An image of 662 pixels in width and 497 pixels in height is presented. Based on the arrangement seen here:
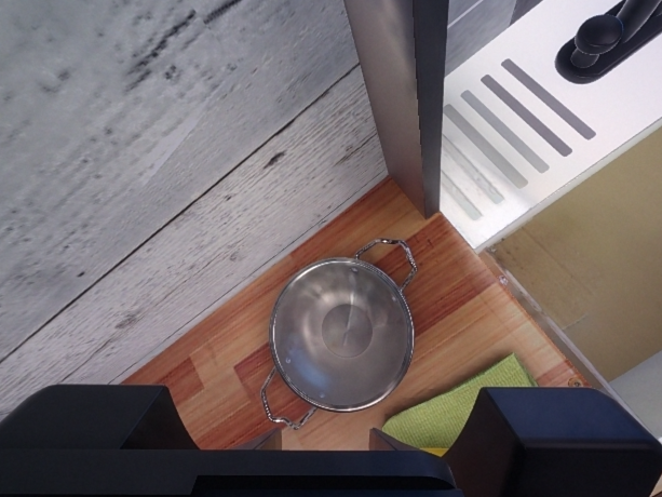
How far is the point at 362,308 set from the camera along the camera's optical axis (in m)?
0.237

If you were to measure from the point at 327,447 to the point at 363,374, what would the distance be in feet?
0.190

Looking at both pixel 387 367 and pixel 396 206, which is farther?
pixel 396 206

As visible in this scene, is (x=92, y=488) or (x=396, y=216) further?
(x=396, y=216)

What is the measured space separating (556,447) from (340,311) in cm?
20.2

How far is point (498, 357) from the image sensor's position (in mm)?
208

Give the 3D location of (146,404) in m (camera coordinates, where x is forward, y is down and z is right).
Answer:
(0.045, 0.022, -0.026)

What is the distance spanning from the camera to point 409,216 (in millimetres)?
241

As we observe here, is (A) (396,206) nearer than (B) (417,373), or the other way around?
(B) (417,373)

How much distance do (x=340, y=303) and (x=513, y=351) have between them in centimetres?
11.7

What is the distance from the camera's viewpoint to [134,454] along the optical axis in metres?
0.037

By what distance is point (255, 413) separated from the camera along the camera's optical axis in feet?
0.801

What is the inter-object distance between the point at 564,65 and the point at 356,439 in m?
0.292

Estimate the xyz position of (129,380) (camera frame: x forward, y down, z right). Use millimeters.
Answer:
(280, 115, -174)

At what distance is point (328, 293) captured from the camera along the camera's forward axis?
0.796ft

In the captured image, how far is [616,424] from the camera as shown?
0.043 metres

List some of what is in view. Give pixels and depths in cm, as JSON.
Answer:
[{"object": "silver metal bowl", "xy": [339, 359], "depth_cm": 23.4}]

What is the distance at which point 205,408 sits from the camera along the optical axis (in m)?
0.256
